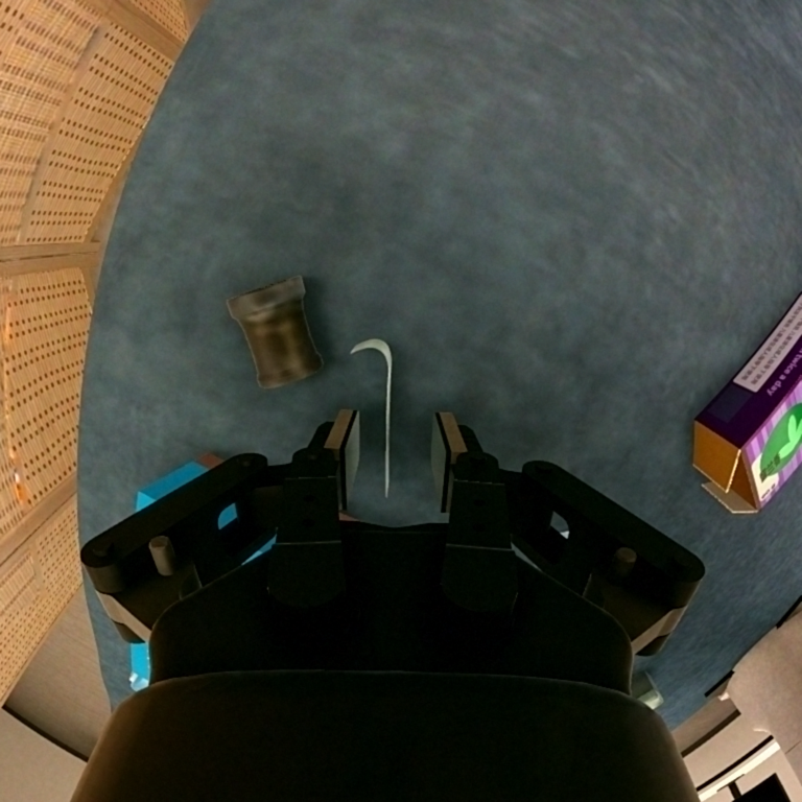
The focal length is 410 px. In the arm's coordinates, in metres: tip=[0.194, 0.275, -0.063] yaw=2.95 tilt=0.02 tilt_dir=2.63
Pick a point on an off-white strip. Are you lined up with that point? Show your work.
Off-white strip: at (379, 345)
Spot straight below the gripper: (395, 420)
Gap right in the image ≈ -0.007 m
Gap up in the image ≈ 0.034 m
Image right, in the arm's axes = (cos(yaw), sin(yaw)) = (cos(2.95), sin(2.95)) = (-0.982, 0.190)
Image up, in the arm's axes = (-sin(yaw), cos(yaw)) = (-0.190, -0.982)
Move = gap right × image right + gap up × image up = -0.007 × (-0.982, 0.190) + 0.034 × (-0.190, -0.982) = (0.000, -0.035) m
Target = tip + move = (0.194, 0.275) + (0.000, -0.035) = (0.194, 0.240) m
Length of the move = √(0.000² + (-0.035)²) = 0.035 m
Lined up (within 0.02 m)? 0.035 ≥ 0.02, so no
